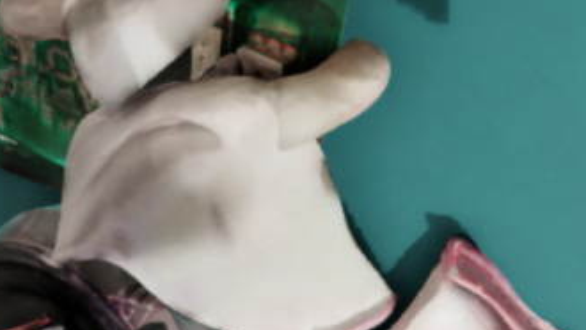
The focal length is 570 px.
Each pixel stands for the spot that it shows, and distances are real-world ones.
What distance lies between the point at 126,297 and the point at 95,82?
4.42 inches

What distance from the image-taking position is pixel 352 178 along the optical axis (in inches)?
8.52

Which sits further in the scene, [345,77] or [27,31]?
[27,31]

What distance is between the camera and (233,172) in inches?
6.53

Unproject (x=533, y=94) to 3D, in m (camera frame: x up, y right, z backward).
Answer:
(0.022, 0.075, -0.169)

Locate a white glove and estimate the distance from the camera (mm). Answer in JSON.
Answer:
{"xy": [244, 196], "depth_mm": 175}

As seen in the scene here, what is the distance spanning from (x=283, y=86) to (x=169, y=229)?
5.5cm

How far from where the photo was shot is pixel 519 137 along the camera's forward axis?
0.581 ft

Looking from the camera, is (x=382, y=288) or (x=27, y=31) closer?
(x=27, y=31)

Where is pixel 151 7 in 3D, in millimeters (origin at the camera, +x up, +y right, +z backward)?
(40, -35, -154)

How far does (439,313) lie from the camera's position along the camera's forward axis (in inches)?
8.00

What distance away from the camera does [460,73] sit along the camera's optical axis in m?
0.178

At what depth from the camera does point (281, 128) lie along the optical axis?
0.532ft

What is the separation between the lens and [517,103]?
0.173m

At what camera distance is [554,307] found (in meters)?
0.196

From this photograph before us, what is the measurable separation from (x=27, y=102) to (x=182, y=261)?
10.4 cm

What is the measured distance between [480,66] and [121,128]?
0.350 ft

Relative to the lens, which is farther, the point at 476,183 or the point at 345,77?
the point at 476,183
